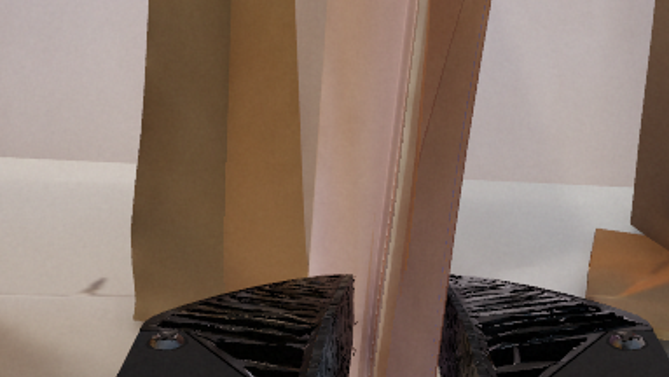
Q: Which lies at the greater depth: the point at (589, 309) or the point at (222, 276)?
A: The point at (222, 276)
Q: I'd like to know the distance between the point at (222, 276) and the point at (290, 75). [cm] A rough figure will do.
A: Approximately 8 cm
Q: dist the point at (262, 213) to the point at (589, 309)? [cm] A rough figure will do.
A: Approximately 26 cm
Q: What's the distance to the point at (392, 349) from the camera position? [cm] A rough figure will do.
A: Approximately 17 cm
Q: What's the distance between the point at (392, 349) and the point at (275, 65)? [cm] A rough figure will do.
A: Approximately 23 cm
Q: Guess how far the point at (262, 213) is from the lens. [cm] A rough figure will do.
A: Approximately 41 cm
